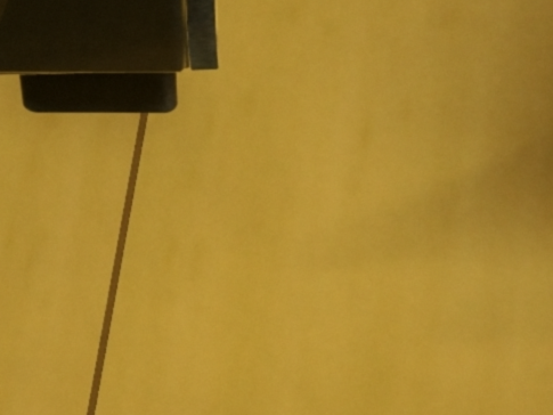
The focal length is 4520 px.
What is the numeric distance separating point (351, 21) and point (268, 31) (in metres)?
0.014

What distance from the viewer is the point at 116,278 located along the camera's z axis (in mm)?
705

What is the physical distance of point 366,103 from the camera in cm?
71.9

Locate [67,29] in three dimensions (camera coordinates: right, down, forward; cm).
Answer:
(-2.6, -2.2, 56.6)

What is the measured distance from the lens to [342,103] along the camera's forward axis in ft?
2.361

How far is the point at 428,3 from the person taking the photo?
729 mm

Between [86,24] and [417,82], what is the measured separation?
0.162 metres

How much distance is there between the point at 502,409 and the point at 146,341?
57 mm

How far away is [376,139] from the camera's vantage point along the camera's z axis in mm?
715

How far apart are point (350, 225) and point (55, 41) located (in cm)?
14.4

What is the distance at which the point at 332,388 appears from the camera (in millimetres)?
691

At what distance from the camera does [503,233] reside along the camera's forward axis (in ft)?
2.307

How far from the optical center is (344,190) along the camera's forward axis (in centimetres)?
71.0

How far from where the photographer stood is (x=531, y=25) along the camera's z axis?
72.4cm

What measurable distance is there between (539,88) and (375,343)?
0.053 m

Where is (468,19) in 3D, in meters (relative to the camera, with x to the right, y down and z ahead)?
(0.031, -0.030, 0.726)

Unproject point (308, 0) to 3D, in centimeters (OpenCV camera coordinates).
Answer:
(0.5, -3.4, 73.1)
